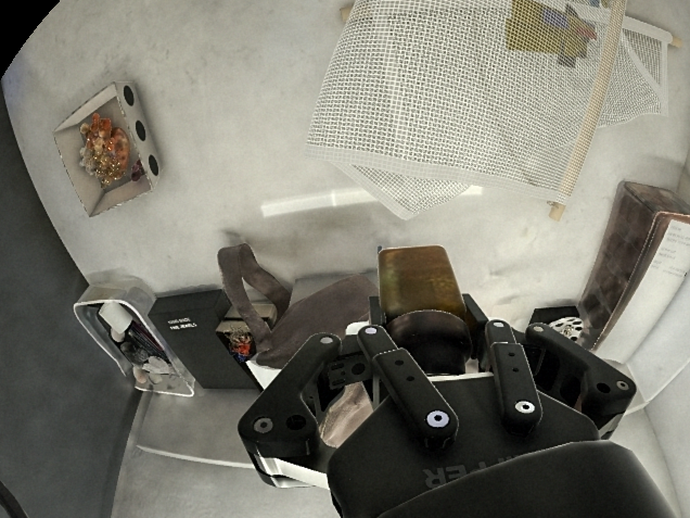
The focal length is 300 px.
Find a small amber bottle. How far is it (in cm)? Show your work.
Position in the image: (406, 277)
Endpoints: (378, 286), (457, 282)
Apparent size = √((457 - 378)² + (286 - 282)²) = 79 px
Actual size ≈ 4.2 cm
Distance from the camera = focal length · actual size / apparent size = 300 · 4.2 / 79 = 15.9 cm
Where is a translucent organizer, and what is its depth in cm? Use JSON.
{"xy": [110, 293], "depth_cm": 27.8}
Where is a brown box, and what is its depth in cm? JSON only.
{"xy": [649, 204], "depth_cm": 19.8}
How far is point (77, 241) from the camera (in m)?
0.249
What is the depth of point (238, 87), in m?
0.177
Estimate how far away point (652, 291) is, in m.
0.251
